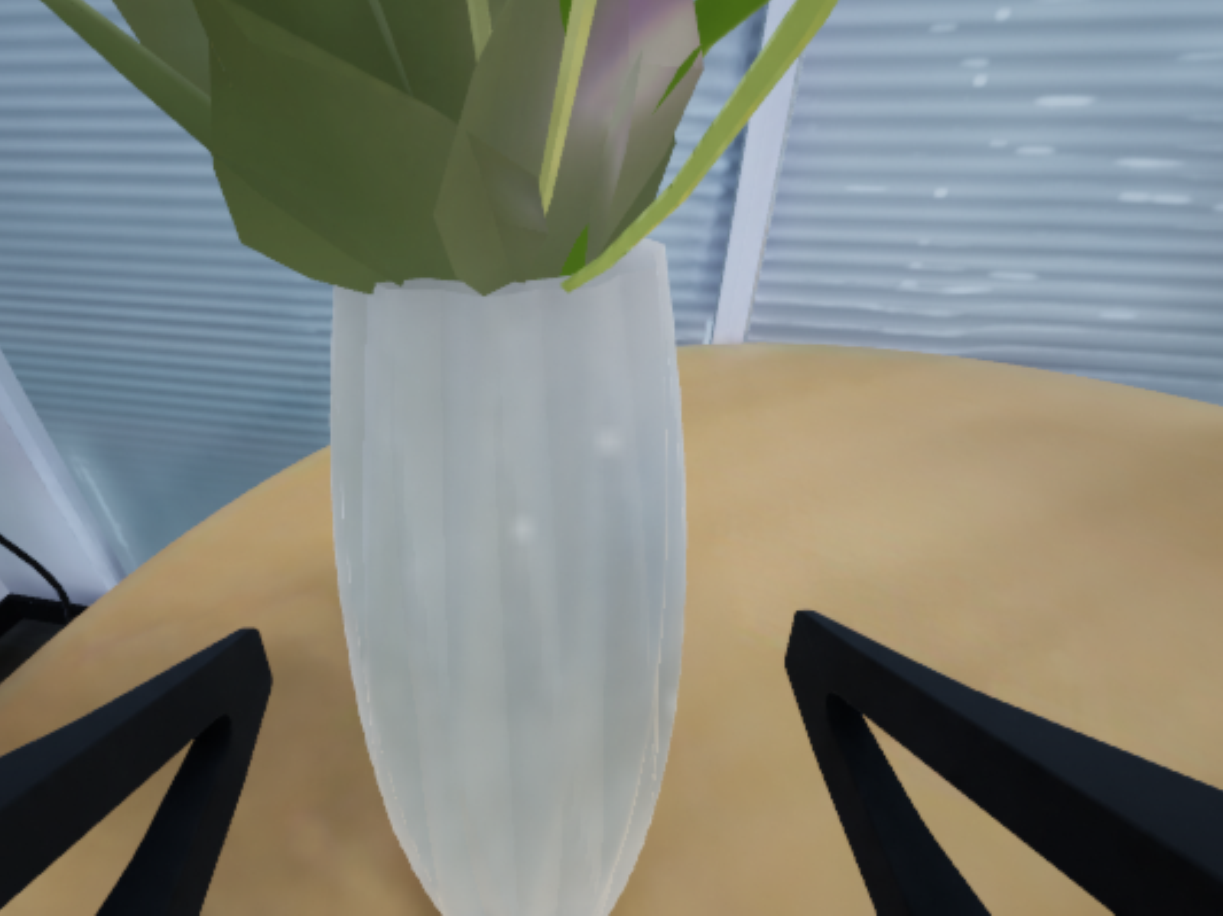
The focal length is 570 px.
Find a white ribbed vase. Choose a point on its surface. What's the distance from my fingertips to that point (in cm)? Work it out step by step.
Where the fingertips would meet: at (531, 645), depth ≈ 10.8 cm
White ribbed vase: at (499, 577), depth ≈ 7.8 cm
Forward = object depth − fingertip depth = 7.8 − 10.8 = -3.0 cm
Right of the fingertips ≈ -0.4 cm
Down from the fingertips ≈ -1.9 cm
Straight-line distance = √(forward² + right² + down²) = √((-3.0)² + (-0.4)² + (-1.9)²) = 3.6 cm
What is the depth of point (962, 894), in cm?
8.0
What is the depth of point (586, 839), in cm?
11.0
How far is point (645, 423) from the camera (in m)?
0.078
